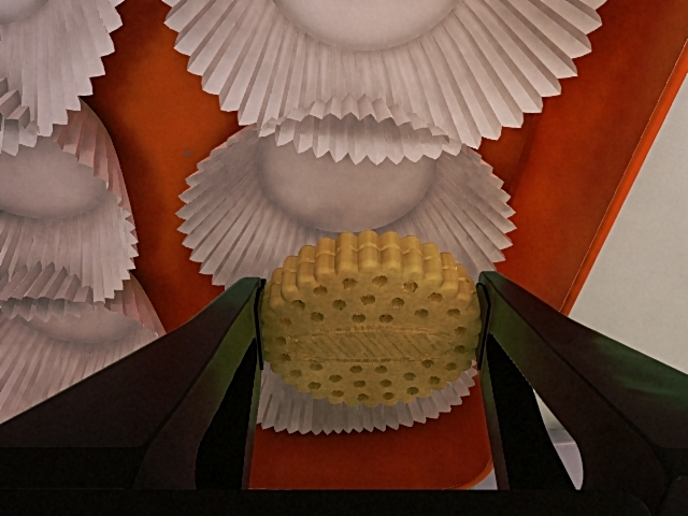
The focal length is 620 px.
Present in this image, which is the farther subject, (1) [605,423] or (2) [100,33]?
(2) [100,33]

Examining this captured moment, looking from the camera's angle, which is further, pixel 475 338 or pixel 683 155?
pixel 683 155

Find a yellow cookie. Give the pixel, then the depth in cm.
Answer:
(396, 328), 13.1 cm

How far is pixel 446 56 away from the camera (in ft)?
0.46

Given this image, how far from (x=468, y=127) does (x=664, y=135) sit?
0.07 m

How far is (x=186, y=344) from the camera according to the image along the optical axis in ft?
0.31

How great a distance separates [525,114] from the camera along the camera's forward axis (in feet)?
0.54

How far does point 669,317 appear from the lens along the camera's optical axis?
22.5cm

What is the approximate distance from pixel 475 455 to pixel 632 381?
0.425 ft

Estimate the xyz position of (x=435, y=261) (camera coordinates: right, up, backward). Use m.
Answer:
(0.018, -0.001, -0.124)

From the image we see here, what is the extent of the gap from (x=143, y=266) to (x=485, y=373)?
11.9cm

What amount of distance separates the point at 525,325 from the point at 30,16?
128 millimetres

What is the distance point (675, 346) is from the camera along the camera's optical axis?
236mm

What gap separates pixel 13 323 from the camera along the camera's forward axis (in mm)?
215

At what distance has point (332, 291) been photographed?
0.406ft

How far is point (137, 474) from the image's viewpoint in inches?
2.43

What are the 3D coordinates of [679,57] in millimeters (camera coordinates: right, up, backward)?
(53, 32, -99)
